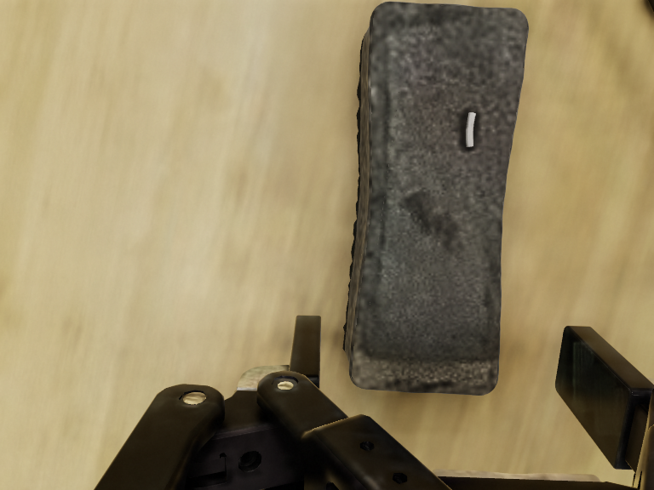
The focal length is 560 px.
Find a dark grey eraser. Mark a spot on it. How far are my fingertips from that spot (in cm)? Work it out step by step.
Where the fingertips would meet: at (433, 339), depth ~ 17.1 cm
Dark grey eraser: at (410, 150), depth ~ 17.4 cm
Forward = object depth - fingertip depth = 17.4 - 17.1 = 0.3 cm
Right of the fingertips ~ -0.7 cm
Down from the fingertips ~ -5.8 cm
Distance = sqrt(forward**2 + right**2 + down**2) = sqrt(0.3**2 + (-0.7)**2 + (-5.8)**2) = 5.8 cm
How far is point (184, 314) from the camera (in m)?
0.212
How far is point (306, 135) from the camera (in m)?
0.204
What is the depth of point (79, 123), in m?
0.204
